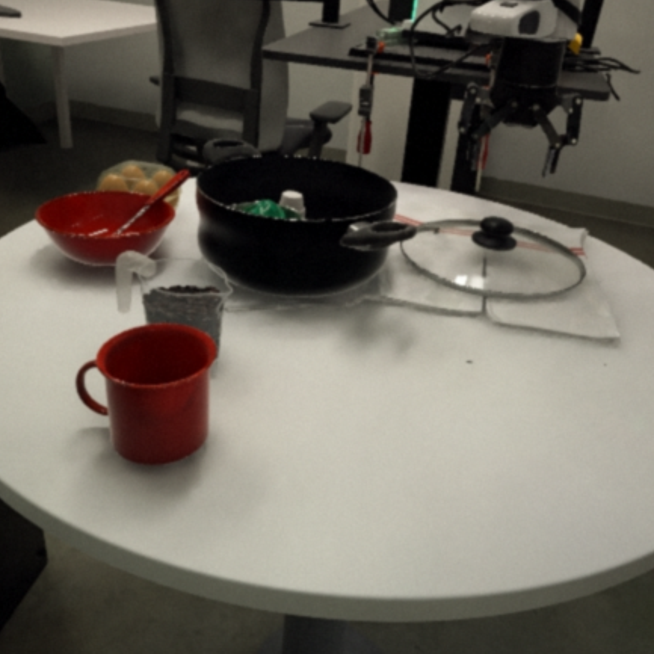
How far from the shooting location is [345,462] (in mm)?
583

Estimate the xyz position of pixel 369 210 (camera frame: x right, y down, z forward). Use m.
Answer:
(0.056, -0.154, 0.940)

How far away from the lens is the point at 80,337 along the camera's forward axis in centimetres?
71.8

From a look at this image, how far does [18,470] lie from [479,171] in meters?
0.90

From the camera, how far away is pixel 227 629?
1.24 meters

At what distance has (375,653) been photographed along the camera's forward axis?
4.019 feet

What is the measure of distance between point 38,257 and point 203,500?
476 mm

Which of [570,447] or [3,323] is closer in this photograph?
[570,447]

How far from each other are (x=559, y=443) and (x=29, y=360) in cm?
49.3

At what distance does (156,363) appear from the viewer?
60.5 centimetres

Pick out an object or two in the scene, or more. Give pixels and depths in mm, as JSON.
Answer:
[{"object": "black pot", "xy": [352, 256], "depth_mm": 797}, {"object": "clear measuring cup", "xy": [171, 268], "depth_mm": 698}, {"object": "red mug", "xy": [163, 378], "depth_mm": 614}, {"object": "white towel", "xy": [384, 284], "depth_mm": 852}, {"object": "clear glass lid", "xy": [494, 249], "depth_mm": 913}]

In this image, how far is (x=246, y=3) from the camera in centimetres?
197.8

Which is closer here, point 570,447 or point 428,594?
point 428,594

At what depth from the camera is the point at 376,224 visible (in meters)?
0.74

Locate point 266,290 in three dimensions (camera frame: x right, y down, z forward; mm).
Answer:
(-68, -41, 803)

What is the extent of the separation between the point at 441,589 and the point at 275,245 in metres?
0.41

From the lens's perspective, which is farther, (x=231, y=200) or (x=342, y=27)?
(x=342, y=27)

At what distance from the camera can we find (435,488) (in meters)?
0.56
